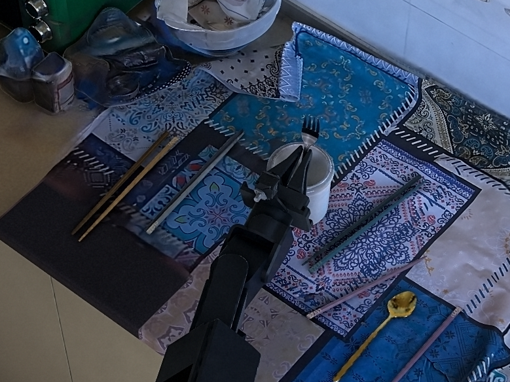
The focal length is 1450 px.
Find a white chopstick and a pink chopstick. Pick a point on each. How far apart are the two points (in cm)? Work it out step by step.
White chopstick: pixel (176, 202), depth ≈ 216.6 cm
Pink chopstick: pixel (317, 311), depth ≈ 204.3 cm
Difference across the image ≈ 25.4 cm
Depth difference = 216.6 - 204.3 = 12.3 cm
Total distance = √(difference across the image² + depth difference²) = √(25.4² + 12.3²) = 28.2 cm
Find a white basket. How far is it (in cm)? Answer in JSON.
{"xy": [248, 33], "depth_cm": 225.6}
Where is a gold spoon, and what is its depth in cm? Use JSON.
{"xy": [402, 300], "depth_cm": 205.2}
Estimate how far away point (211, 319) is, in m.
1.829
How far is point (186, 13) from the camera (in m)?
2.256
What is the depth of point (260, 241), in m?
1.979
